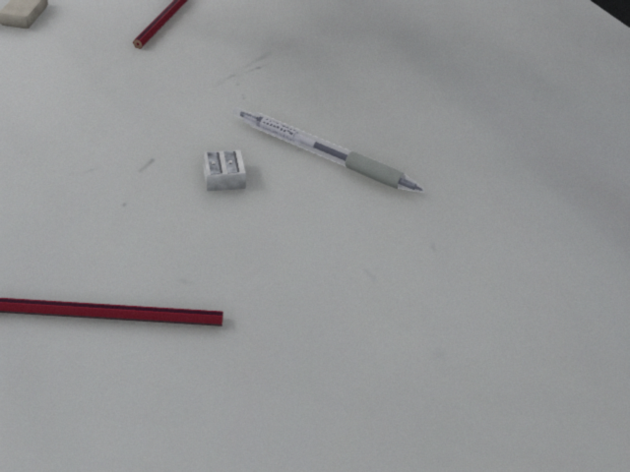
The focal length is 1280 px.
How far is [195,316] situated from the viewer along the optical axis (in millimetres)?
706

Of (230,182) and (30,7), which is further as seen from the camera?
(30,7)

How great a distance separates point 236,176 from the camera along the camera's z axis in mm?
798

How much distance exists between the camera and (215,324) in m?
0.708

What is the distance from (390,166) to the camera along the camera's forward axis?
31.97 inches

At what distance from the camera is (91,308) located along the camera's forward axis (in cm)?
70.5

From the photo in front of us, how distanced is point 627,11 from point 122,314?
90.1 cm

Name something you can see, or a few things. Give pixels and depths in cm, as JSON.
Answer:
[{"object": "silver pencil sharpener", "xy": [217, 170], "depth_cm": 79.7}, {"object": "red pencil", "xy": [147, 317], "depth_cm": 70.6}, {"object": "pen", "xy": [363, 168], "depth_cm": 81.5}]

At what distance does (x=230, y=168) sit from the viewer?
79.9 cm

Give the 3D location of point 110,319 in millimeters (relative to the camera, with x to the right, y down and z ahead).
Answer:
(-113, 46, 709)

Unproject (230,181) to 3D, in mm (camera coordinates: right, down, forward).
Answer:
(-52, -34, 799)

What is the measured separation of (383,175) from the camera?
0.809 meters

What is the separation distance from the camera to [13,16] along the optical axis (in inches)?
36.65

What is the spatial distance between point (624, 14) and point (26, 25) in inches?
29.48

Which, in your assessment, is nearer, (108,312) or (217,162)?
(108,312)

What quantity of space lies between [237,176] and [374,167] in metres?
0.087

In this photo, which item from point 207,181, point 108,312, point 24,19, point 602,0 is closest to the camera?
point 108,312
